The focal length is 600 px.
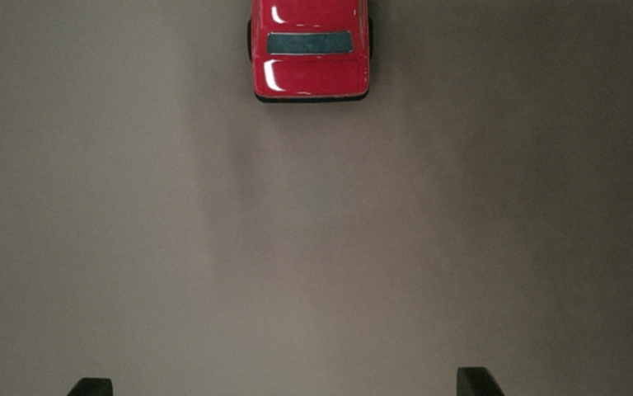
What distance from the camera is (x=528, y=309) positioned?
0.266 metres

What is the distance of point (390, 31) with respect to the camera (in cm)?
24.3

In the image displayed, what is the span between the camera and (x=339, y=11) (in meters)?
0.205

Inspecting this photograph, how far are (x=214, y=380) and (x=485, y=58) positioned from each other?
18.2 centimetres

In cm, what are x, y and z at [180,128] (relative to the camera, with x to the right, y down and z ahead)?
(-5.6, -2.9, 25.1)

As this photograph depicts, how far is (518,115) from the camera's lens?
0.818ft

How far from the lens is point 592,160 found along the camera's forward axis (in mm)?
253

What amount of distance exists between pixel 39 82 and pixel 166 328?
11.7cm

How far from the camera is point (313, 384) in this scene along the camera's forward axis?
273 millimetres

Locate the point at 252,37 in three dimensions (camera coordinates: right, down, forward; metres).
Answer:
(-0.023, -0.059, 0.221)

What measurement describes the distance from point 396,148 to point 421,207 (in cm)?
2.7

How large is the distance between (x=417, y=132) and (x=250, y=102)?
0.070 metres

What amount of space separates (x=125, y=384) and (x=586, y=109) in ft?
0.764

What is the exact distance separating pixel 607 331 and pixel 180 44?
0.221 meters

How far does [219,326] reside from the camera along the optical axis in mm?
268

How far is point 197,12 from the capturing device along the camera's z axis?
24.2cm

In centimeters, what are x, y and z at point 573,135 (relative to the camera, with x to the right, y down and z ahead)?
(10.7, -2.6, 25.1)

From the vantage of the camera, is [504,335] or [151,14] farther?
[504,335]

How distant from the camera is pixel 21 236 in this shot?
10.24 inches

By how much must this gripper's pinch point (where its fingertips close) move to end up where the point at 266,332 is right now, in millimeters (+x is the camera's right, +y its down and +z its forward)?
(-15, 8, 104)

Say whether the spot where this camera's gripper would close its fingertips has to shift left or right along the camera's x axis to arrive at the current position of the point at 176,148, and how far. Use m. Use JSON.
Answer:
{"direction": "left", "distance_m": 0.052}

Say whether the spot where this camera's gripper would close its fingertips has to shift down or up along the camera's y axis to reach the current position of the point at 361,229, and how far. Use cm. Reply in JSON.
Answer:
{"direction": "up", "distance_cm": 3.8}

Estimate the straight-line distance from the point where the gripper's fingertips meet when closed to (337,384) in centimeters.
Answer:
11.4

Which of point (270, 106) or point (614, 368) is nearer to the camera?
point (270, 106)

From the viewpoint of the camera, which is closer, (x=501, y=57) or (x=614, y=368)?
(x=501, y=57)
